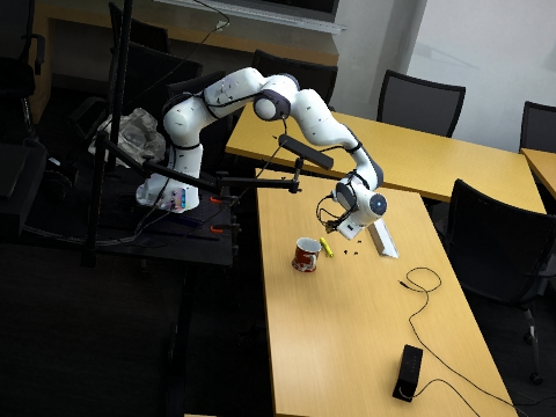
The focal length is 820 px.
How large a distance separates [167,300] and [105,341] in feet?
1.382

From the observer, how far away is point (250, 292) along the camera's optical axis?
4.057 m

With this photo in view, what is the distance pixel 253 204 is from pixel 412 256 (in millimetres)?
898

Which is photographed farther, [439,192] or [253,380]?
[439,192]

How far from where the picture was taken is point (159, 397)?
3.296 meters

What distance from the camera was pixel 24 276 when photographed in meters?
3.822

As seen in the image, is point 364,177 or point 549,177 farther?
point 549,177

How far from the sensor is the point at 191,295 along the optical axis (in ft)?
10.222

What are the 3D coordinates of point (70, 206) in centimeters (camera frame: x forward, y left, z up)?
(286.5, 72.3, 0.6)

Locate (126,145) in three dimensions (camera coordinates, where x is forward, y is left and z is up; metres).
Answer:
(3.915, 0.720, 0.301)

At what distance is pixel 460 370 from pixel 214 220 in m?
0.999

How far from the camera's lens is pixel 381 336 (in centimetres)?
268.9

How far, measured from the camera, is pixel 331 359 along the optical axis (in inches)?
99.66

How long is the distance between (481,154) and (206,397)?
76.72 inches

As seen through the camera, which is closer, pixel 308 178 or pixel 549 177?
pixel 308 178

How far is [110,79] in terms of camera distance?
13.506 feet

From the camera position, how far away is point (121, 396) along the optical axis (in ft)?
10.699
